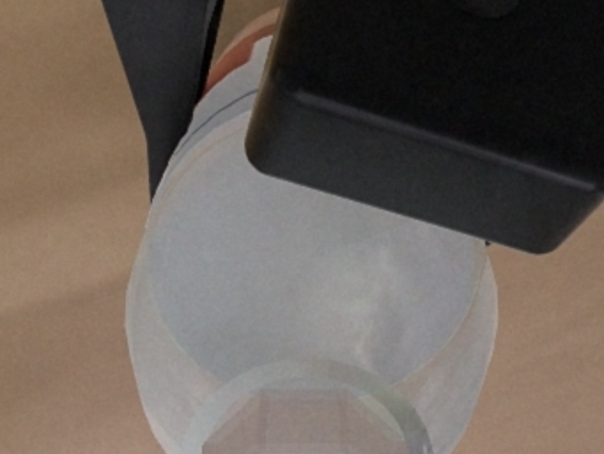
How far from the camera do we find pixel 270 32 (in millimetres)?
283

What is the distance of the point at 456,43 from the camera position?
136 millimetres

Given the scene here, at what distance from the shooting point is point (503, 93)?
0.442 feet

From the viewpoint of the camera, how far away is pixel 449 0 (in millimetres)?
139

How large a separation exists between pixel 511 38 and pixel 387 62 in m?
0.016

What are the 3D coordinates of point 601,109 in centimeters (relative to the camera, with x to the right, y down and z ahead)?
(3.4, -1.3, 13.7)

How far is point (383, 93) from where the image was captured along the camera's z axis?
0.432 ft

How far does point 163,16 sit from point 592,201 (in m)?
0.100

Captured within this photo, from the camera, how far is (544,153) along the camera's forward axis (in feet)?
0.438

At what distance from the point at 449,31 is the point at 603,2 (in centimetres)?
2.0

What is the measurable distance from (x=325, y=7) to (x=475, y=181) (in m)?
0.026

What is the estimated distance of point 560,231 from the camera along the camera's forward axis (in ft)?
0.474

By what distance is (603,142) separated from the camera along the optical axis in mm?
135

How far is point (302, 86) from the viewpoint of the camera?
0.131m

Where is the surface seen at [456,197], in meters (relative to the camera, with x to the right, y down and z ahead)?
(0.018, -0.003, 0.142)

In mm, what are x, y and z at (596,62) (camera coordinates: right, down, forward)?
(33, -19, 139)

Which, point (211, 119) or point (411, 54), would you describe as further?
point (211, 119)

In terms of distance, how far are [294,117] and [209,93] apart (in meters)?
0.124
